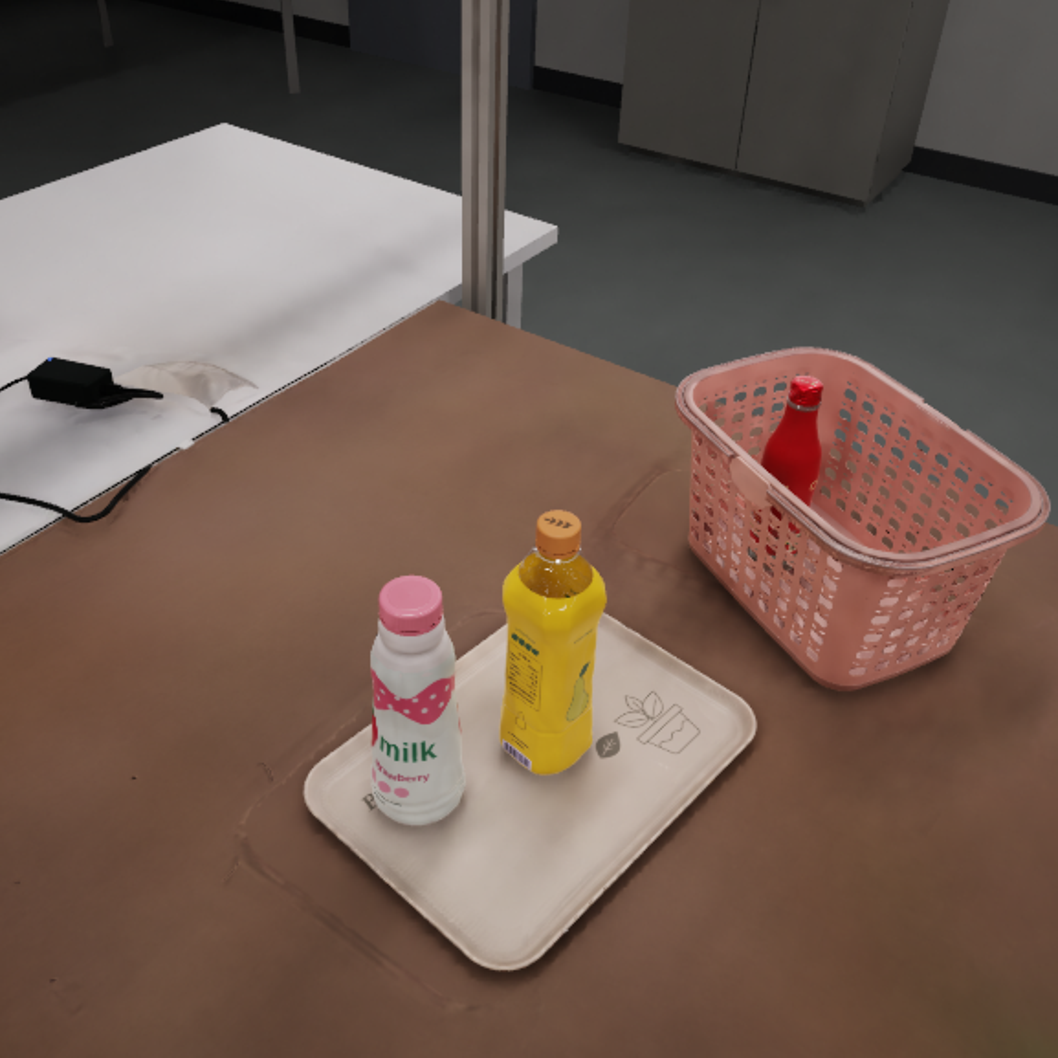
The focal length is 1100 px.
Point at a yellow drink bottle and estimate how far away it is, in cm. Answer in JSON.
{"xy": [545, 659], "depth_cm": 75.1}
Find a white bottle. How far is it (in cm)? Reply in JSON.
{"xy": [404, 686], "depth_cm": 70.5}
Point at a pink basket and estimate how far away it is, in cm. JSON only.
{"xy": [866, 629], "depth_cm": 84.2}
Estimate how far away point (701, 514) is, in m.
0.990
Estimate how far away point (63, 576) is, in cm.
100.0
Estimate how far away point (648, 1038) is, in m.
0.670
